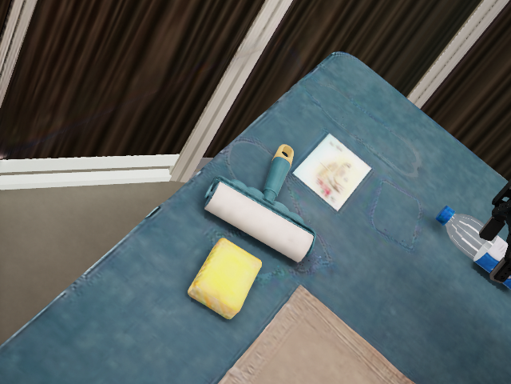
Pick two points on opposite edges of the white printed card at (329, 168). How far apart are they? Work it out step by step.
Physical size: about 9.4 cm
Endpoints: (311, 153), (354, 189)
Size in pixels = sqrt((354 - 311)^2 + (189 - 153)^2) = 56 px
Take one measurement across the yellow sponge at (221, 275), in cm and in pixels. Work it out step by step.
Physical size: about 7.1 cm
Endpoints: (202, 264), (248, 291)
Size in pixels = sqrt((248 - 202)^2 + (291 - 264)^2) = 53 px
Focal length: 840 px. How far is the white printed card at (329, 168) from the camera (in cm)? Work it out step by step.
Depth = focal length * physical size / size in pixels = 840 * 9.4 / 56 = 141.0 cm
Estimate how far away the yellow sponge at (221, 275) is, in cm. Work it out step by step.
Depth = focal length * physical size / size in pixels = 840 * 7.1 / 53 = 112.5 cm
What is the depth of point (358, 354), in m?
1.18
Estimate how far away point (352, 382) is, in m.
1.14
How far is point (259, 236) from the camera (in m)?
1.21
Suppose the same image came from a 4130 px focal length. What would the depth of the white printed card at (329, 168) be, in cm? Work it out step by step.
Depth = focal length * physical size / size in pixels = 4130 * 9.4 / 56 = 693.2 cm
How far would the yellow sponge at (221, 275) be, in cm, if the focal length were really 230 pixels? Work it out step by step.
Depth = focal length * physical size / size in pixels = 230 * 7.1 / 53 = 30.8 cm
